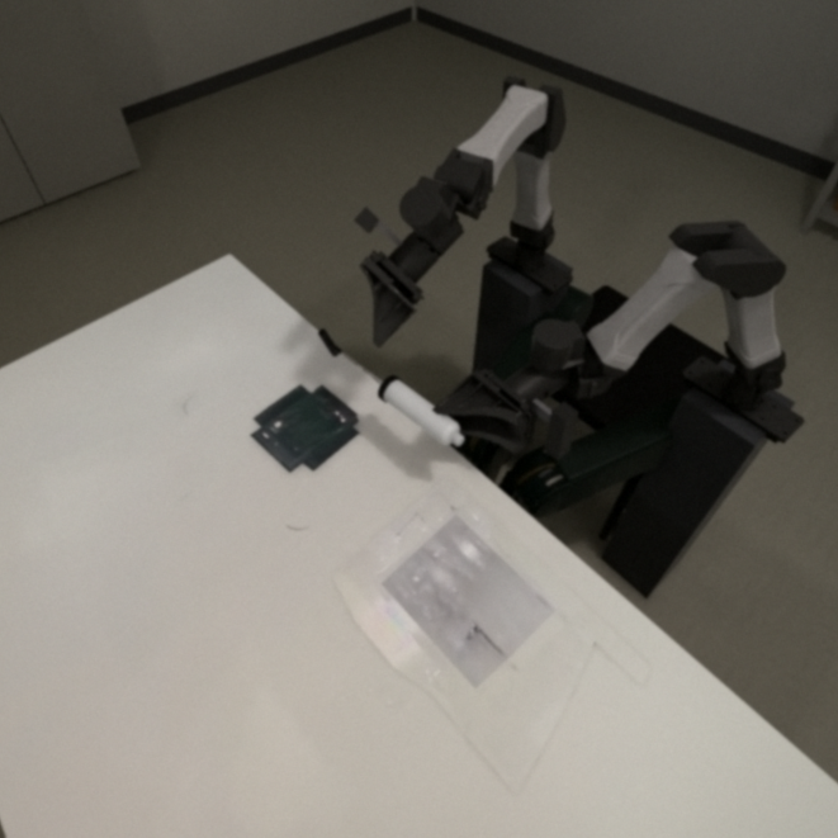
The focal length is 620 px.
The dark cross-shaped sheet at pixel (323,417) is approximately 14.9 cm in width.
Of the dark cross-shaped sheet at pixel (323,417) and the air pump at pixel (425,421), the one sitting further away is the dark cross-shaped sheet.
